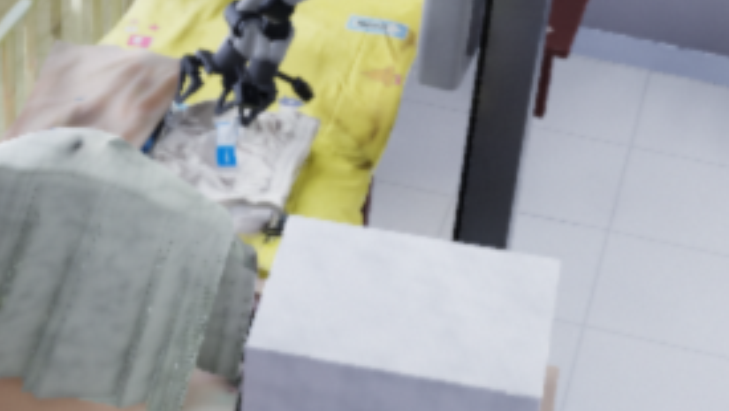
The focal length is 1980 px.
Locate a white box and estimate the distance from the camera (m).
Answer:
(364, 383), 3.053 m

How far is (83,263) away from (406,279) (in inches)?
21.60

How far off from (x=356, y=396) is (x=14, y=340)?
2.076 feet

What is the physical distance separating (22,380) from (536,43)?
1167 millimetres

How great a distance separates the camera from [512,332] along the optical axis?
10.284 feet

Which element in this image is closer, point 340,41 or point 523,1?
point 523,1

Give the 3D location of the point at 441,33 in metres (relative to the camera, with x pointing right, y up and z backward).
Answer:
(0.146, 0.327, -3.754)

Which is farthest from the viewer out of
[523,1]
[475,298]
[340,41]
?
[340,41]

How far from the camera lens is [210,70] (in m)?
3.414

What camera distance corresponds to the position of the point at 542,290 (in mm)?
3230

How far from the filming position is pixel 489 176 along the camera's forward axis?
3946mm

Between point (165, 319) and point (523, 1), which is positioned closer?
point (165, 319)

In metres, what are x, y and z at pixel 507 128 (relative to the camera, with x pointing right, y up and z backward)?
(0.280, 0.150, -3.872)

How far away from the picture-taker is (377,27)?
4257 mm

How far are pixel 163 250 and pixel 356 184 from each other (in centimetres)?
57.8

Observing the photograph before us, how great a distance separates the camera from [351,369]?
304.2cm

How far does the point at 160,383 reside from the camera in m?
3.294

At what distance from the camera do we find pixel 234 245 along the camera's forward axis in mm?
3402
